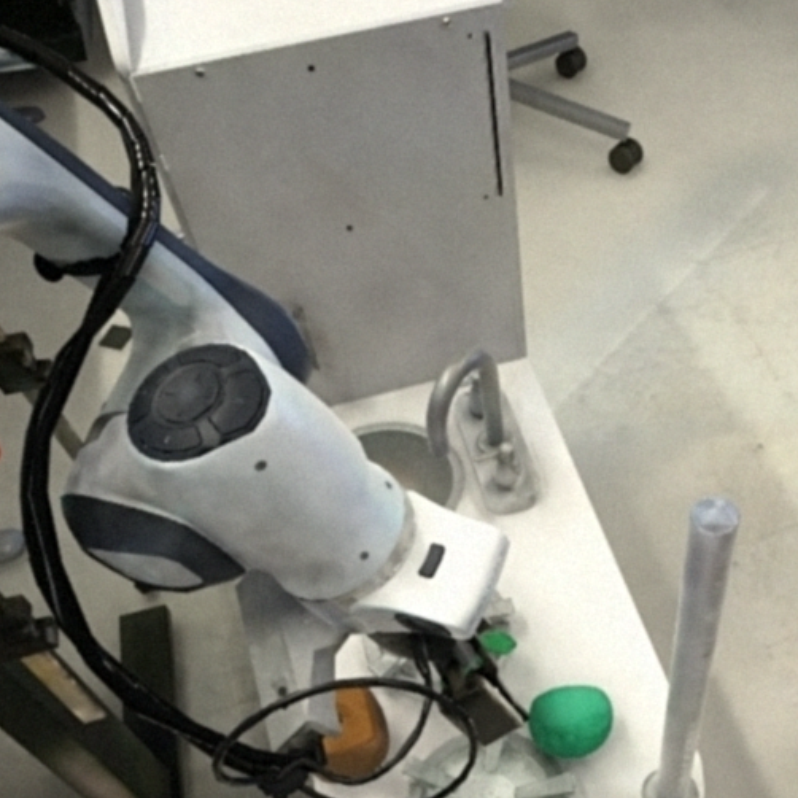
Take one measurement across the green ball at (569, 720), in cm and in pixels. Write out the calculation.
Real size ≈ 5.8 cm
Edge pixels: (569, 685), (569, 759)
Size in the image = 759 - 685 = 74 px
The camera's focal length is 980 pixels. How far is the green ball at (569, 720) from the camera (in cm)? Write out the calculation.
Distance from the camera = focal length × real size / size in the image = 980 × 5.8 / 74 = 76.8 cm
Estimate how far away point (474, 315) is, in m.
1.01
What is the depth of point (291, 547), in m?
0.49
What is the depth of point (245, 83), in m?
0.76
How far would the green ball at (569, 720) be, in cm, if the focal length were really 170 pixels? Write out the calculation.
Distance from the camera = focal length × real size / size in the image = 170 × 5.8 / 74 = 13.3 cm
